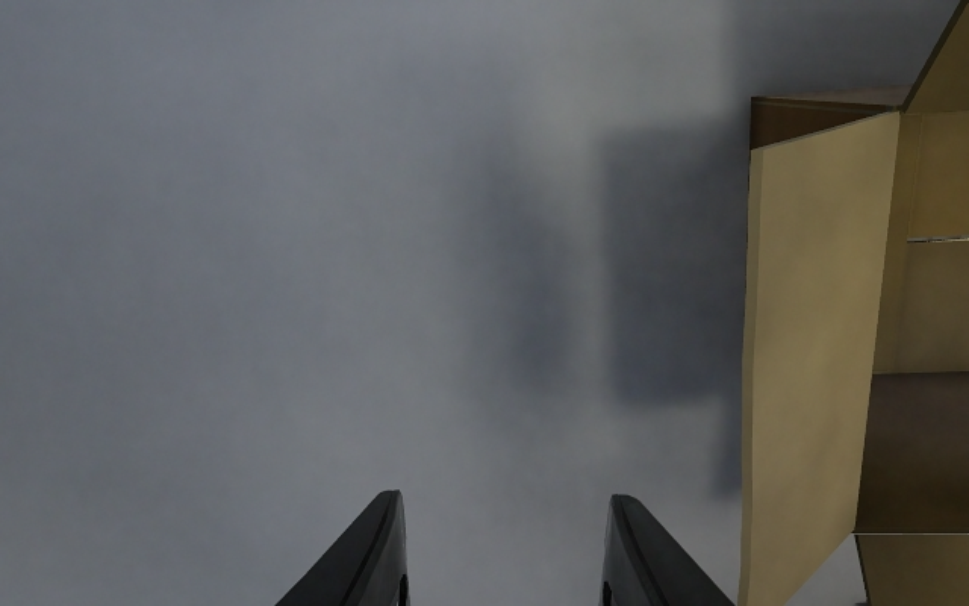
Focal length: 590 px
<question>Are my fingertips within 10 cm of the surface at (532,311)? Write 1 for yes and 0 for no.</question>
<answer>0</answer>
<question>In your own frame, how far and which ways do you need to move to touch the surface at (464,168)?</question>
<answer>Should be 1.7 cm to the left, 0.9 cm up and 20.4 cm forward.</answer>
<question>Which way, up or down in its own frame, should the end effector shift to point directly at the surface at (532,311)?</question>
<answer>For pointing at the surface at (532,311), the required vertical shift in gripper coordinates is down.</answer>
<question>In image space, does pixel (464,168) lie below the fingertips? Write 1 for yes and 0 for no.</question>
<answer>0.</answer>
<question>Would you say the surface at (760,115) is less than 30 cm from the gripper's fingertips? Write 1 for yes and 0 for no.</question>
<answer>1</answer>
